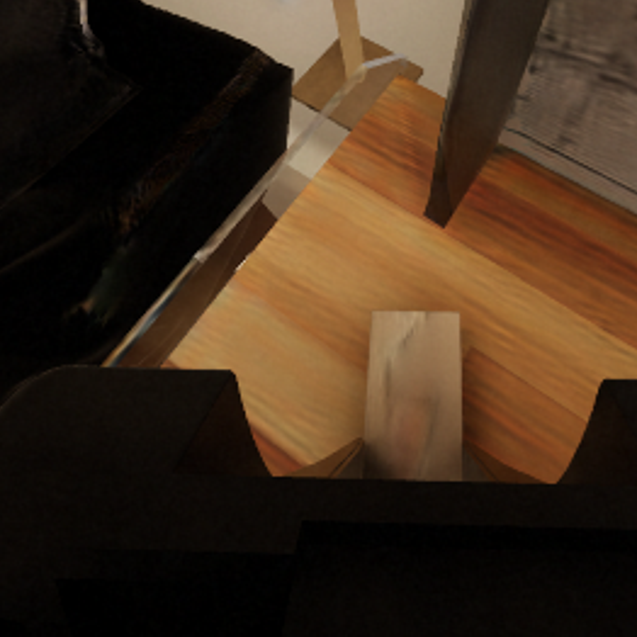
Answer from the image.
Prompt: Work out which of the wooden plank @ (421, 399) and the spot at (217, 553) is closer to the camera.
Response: The spot at (217, 553)

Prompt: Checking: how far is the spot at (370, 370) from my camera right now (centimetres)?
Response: 15.8cm

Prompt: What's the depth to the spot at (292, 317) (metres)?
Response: 0.189m

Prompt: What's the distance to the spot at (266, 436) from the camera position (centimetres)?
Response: 18.6cm

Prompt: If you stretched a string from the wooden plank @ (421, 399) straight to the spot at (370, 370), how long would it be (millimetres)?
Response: 18mm

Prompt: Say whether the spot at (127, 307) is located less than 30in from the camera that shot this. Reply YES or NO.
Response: YES

